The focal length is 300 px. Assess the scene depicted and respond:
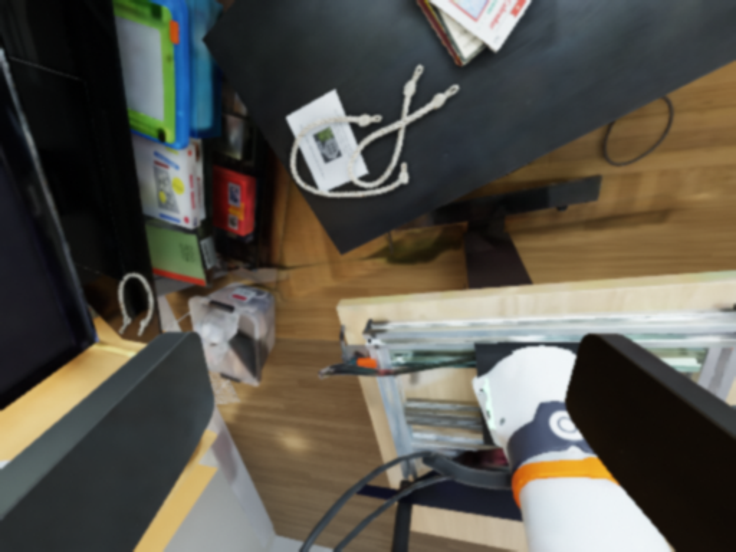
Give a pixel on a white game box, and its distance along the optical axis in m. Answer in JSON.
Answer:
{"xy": [199, 147], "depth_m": 0.914}

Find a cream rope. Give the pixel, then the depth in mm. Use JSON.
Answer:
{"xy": [407, 120], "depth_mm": 600}

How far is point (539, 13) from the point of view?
0.50 metres

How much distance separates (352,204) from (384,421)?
502mm

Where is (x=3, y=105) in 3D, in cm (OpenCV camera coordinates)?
(-72.0, -33.7, 59.8)

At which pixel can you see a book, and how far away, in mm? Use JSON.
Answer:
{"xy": [462, 48], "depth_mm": 521}

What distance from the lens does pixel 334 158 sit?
0.69m

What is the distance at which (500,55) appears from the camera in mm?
538

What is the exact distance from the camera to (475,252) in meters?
0.92

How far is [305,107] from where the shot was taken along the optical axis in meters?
0.65

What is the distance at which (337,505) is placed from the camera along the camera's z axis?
0.707ft

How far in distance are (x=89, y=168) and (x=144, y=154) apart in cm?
17.9

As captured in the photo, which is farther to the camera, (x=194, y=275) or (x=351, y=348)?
(x=194, y=275)

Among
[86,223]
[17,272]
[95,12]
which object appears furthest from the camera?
[86,223]

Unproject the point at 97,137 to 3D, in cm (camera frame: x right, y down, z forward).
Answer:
(-63.0, -32.2, 70.3)

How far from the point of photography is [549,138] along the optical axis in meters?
0.58

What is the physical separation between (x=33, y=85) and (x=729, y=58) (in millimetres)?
1313

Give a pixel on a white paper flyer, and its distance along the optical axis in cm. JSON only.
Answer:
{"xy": [337, 137], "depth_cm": 66.5}

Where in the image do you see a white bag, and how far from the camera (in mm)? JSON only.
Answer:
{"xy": [220, 319], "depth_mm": 1465}

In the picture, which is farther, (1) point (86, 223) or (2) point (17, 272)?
(1) point (86, 223)

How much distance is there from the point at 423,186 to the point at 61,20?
794mm

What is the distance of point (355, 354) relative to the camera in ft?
1.81

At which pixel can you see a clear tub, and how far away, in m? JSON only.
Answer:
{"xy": [227, 358], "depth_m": 1.617}
